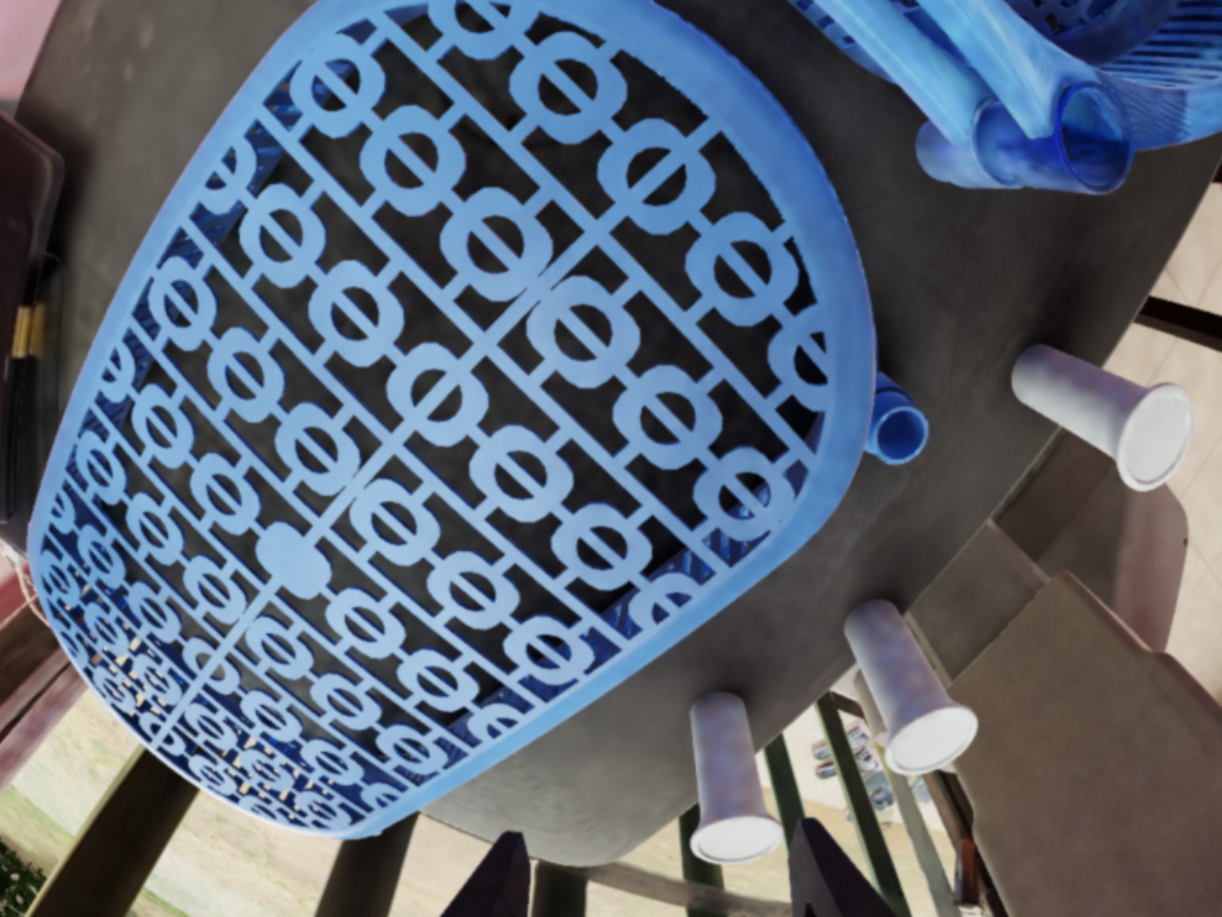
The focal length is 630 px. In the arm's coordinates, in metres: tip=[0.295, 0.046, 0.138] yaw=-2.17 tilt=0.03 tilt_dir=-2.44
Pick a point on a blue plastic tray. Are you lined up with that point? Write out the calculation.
Blue plastic tray: at (851, 411)
Where the gripper would land: (650, 641)
Error right in the picture ~ 0.044 m
Error up in the picture ~ 0.059 m
Picture right, in the arm's axes = (cos(yaw), sin(yaw)) = (cos(-2.17), sin(-2.17)) = (-0.564, -0.826)
Picture up, in the arm's axes = (-sin(yaw), cos(yaw)) = (0.826, -0.564)
Move = error right * picture right + error up * picture up = 0.044 * (-0.564, -0.826) + 0.059 * (0.826, -0.564) = (0.024, -0.070) m
New position = tip + move = (0.295, 0.046) + (0.024, -0.070) = (0.319, -0.024) m
Distance to move = sqrt(0.024**2 + (-0.070)**2) = 0.074 m
Lined up (within 0.02 m)? 0.074 >= 0.02, so no
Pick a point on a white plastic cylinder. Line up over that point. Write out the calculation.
White plastic cylinder: at (727, 810)
Where the gripper would land: (650, 641)
Error right in the picture ~ 0.025 m
Error up in the picture ~ -0.074 m
Picture right, in the arm's axes = (cos(yaw), sin(yaw)) = (cos(-2.17), sin(-2.17)) = (-0.564, -0.826)
Picture up, in the arm's axes = (-sin(yaw), cos(yaw)) = (0.826, -0.564)
Move = error right * picture right + error up * picture up = 0.025 * (-0.564, -0.826) + (-0.074) * (0.826, -0.564) = (-0.075, 0.021) m
New position = tip + move = (0.295, 0.046) + (-0.075, 0.021) = (0.220, 0.067) m
Distance to move = sqrt((-0.075)**2 + 0.021**2) = 0.078 m
Lined up already (within 0.02 m)? 0.078 >= 0.02, so no
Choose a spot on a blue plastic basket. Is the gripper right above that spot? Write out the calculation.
Blue plastic basket: at (1091, 69)
Where the gripper would land: (650, 641)
Error right in the picture ~ 0.079 m
Error up in the picture ~ 0.134 m
Picture right, in the arm's axes = (cos(yaw), sin(yaw)) = (cos(-2.17), sin(-2.17)) = (-0.564, -0.826)
Picture up, in the arm's axes = (-sin(yaw), cos(yaw)) = (0.826, -0.564)
Move = error right * picture right + error up * picture up = 0.079 * (-0.564, -0.826) + 0.134 * (0.826, -0.564) = (0.066, -0.141) m
New position = tip + move = (0.295, 0.046) + (0.066, -0.141) = (0.361, -0.095) m
Distance to move = sqrt(0.066**2 + (-0.141)**2) = 0.156 m
Lined up (within 0.02 m)? 0.156 >= 0.02, so no
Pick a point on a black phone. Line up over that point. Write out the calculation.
Black phone: at (22, 177)
Where the gripper would land: (650, 641)
Error right in the picture ~ -0.226 m
Error up in the picture ~ 0.138 m
Picture right, in the arm's axes = (cos(yaw), sin(yaw)) = (cos(-2.17), sin(-2.17)) = (-0.564, -0.826)
Picture up, in the arm's axes = (-sin(yaw), cos(yaw)) = (0.826, -0.564)
Move = error right * picture right + error up * picture up = -0.226 * (-0.564, -0.826) + 0.138 * (0.826, -0.564) = (0.241, 0.109) m
New position = tip + move = (0.295, 0.046) + (0.241, 0.109) = (0.536, 0.155) m
Distance to move = sqrt(0.241**2 + 0.109**2) = 0.265 m
Lined up already (within 0.02 m)? 0.265 >= 0.02, so no
